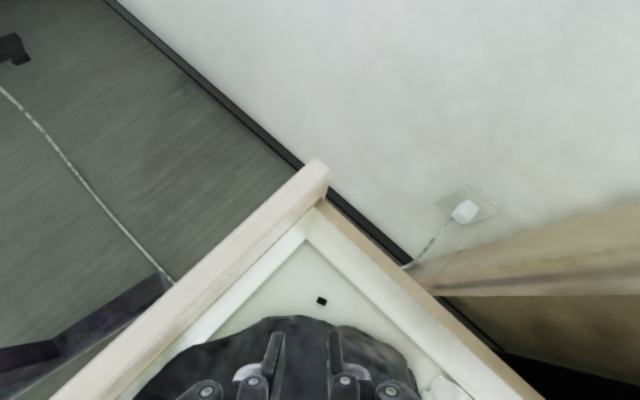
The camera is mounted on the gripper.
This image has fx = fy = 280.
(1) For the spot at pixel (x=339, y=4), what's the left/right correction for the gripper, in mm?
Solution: To line the gripper up with the spot at pixel (x=339, y=4), it needs to move 35 mm right.
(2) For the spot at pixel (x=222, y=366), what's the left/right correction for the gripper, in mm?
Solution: To line the gripper up with the spot at pixel (x=222, y=366), it needs to move 79 mm left.
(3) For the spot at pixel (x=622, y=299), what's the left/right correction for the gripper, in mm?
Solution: To line the gripper up with the spot at pixel (x=622, y=299), it needs to move 348 mm right.
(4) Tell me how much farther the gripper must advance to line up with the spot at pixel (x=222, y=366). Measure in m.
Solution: For the fingertips to be even with the spot at pixel (x=222, y=366), the arm must advance 0.080 m.
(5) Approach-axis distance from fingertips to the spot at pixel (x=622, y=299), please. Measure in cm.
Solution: Only counting the approach direction, the spot at pixel (x=622, y=299) is forward of the fingertip plane by 14.8 cm.
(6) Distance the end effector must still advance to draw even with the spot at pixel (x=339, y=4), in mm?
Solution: Measured along the approach axis, the fingertips are short of the spot at pixel (x=339, y=4) by 262 mm.
